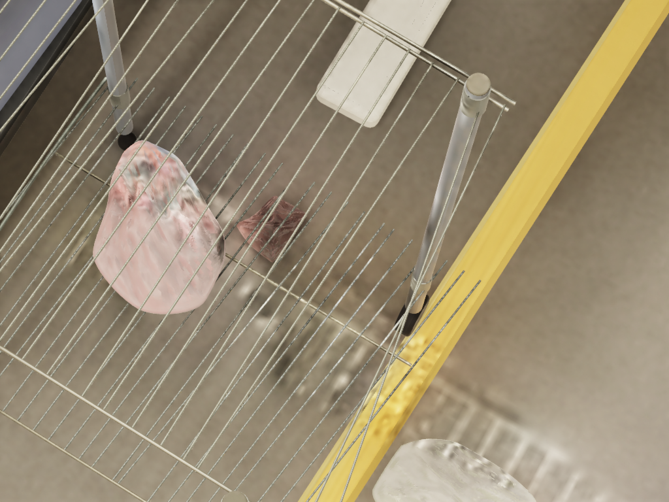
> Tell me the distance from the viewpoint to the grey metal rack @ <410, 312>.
183 centimetres.
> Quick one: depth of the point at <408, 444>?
180 centimetres.
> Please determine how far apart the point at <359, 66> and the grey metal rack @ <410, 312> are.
27 centimetres.
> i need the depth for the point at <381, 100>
191 centimetres.
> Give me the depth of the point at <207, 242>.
170 centimetres.
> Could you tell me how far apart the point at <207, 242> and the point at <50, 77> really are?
23 centimetres.
